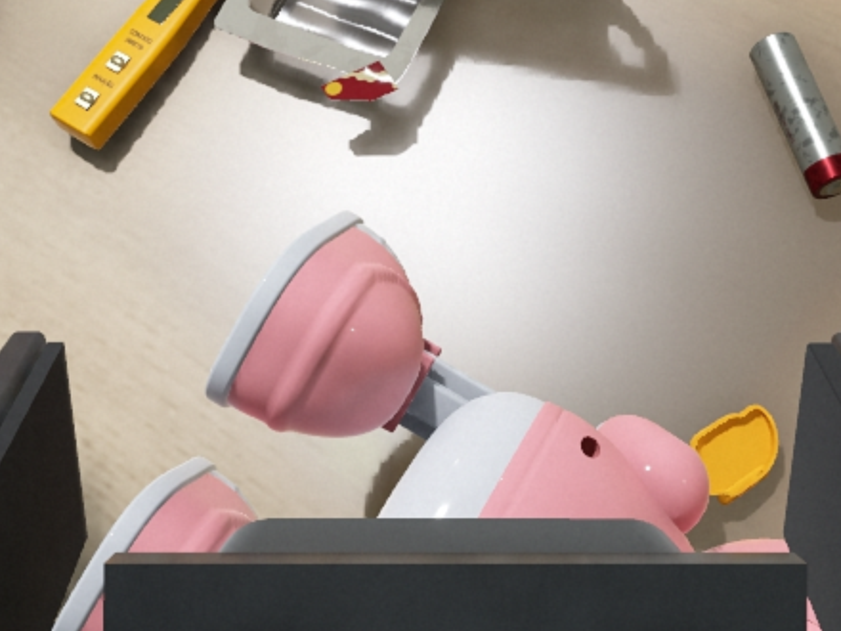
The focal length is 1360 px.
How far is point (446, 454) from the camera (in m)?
0.272
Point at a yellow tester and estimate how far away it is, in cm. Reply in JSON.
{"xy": [104, 83], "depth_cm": 43.0}
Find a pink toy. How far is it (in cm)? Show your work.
Position in the image: (297, 373)
Endpoints: (244, 307), (697, 522)
Apparent size = sqrt((697 - 244)^2 + (522 - 307)^2) = 501 px
Actual size: about 10.8 cm
Distance = focal length * actual size / apparent size = 1360 * 10.8 / 501 = 29.3 cm
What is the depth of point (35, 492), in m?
0.151
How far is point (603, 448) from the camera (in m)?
0.286
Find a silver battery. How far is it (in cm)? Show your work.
Position in the image: (826, 161)
Endpoints: (767, 36), (839, 194)
Apparent size = sqrt((839 - 767)^2 + (194 - 36)^2) = 174 px
Actual size: about 5.1 cm
Distance = focal length * actual size / apparent size = 1360 * 5.1 / 174 = 39.9 cm
